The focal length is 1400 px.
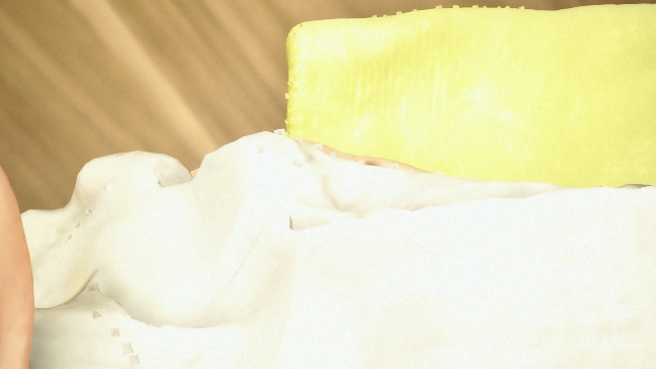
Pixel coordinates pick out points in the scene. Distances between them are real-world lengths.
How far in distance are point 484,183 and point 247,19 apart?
13.9 cm

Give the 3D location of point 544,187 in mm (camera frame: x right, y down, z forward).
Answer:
(29, 0, 187)

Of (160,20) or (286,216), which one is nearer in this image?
(286,216)

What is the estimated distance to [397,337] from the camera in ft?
0.610

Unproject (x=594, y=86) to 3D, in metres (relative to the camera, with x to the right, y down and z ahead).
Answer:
(0.056, -0.021, 0.295)

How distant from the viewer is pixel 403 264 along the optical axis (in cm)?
18.7

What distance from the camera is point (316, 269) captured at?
7.65 inches

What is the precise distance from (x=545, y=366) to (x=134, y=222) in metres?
0.085

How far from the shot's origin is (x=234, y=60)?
314 mm

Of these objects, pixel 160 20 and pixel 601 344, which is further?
pixel 160 20

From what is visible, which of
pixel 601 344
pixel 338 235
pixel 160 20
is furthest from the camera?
pixel 160 20

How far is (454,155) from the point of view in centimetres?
29.3

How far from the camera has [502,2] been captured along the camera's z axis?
1.043 ft

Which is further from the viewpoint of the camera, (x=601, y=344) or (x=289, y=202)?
(x=289, y=202)

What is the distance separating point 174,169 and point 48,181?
6.9cm

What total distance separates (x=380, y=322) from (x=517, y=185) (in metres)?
0.026

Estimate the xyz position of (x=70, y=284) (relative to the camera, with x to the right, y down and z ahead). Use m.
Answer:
(-0.044, 0.017, 0.240)

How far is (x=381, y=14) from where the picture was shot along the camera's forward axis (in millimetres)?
318

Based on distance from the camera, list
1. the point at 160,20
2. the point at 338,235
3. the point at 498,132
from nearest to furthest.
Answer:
the point at 338,235
the point at 498,132
the point at 160,20

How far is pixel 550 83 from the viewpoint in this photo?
11.66 inches

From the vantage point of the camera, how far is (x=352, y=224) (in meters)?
0.191

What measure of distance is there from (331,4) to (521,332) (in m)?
0.156

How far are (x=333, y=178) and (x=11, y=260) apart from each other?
2.22 inches
